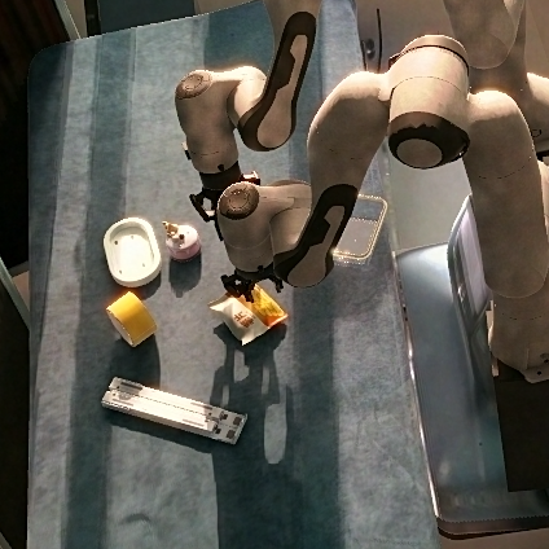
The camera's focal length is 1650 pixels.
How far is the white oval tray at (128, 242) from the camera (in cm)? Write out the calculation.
Physical size ≈ 10.0 cm
Edges: (107, 259), (156, 245)
Size in the image = sqrt((156 - 107)^2 + (259 - 245)^2) = 51 px
Depth = focal length * physical size / size in the image = 1650 * 10.0 / 51 = 323.5 cm
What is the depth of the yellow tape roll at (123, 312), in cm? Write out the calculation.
Physical size ≈ 9.0 cm
Edges: (117, 300), (146, 339)
Size in the image = sqrt((146 - 117)^2 + (339 - 300)^2) = 49 px
Depth = focal length * physical size / size in the image = 1650 * 9.0 / 49 = 303.1 cm
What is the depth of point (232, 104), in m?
2.898
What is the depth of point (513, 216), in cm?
256.5
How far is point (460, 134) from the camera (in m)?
2.411
